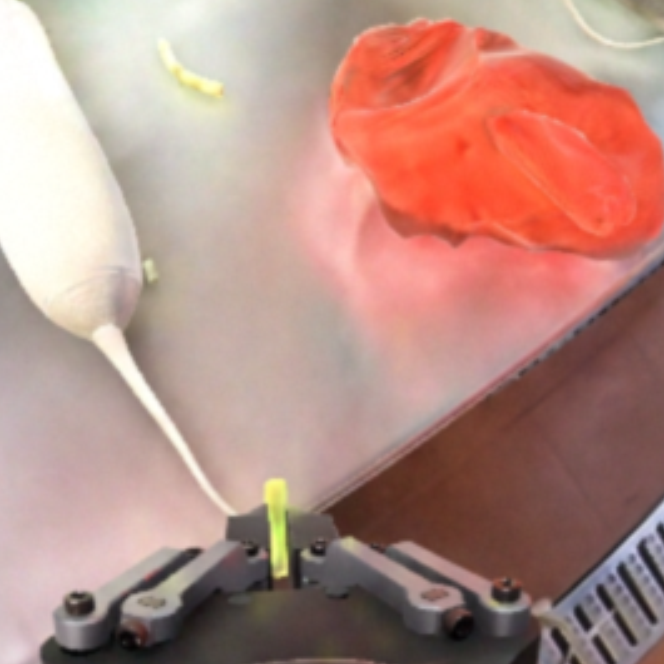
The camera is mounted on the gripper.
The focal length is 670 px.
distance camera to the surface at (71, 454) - 0.280 m.
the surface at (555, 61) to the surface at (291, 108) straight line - 0.163 m.
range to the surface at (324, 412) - 0.302 m.
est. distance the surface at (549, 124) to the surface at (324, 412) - 0.158 m.
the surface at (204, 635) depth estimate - 0.113 m.
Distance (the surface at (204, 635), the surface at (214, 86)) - 0.319 m.
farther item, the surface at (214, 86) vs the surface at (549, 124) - The surface at (214, 86).
